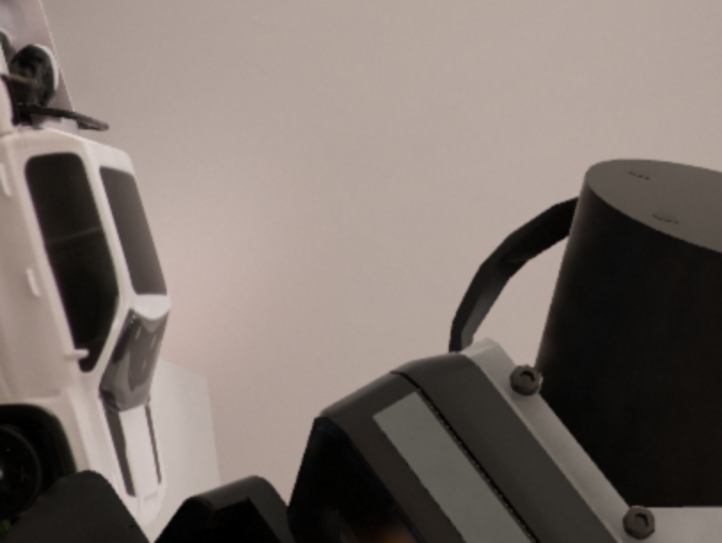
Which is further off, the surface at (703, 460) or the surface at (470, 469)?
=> The surface at (703, 460).
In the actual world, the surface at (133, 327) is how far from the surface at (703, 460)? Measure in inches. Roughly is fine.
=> 15 inches.
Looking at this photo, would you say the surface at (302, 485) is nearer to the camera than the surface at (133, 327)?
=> Yes.
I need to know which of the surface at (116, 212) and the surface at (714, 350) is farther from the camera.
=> The surface at (116, 212).
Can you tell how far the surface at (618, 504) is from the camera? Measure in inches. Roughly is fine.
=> 7 inches.
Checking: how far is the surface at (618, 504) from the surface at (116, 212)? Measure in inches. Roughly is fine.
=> 18 inches.
